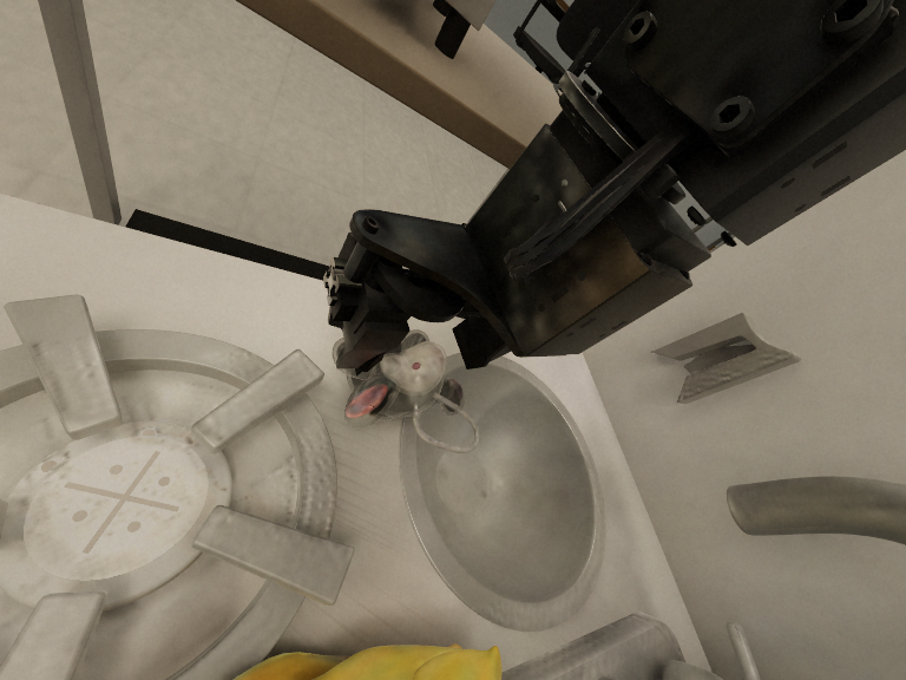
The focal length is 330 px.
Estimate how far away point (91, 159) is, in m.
0.528
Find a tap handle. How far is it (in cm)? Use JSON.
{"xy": [749, 662], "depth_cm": 14.8}
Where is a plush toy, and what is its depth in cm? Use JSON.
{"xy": [395, 378], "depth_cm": 13.7}
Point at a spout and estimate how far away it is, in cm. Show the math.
Position in the image: (846, 503)
Edge pixels: (815, 533), (818, 477)
Apparent size = √((818 − 815)² + (533 − 477)²) = 56 px
Real size ≈ 2.1 cm
Distance = focal length × real size ÷ apparent size = 330 × 2.1 ÷ 56 = 12.4 cm
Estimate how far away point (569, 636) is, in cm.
17.0
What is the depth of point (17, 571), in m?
0.086
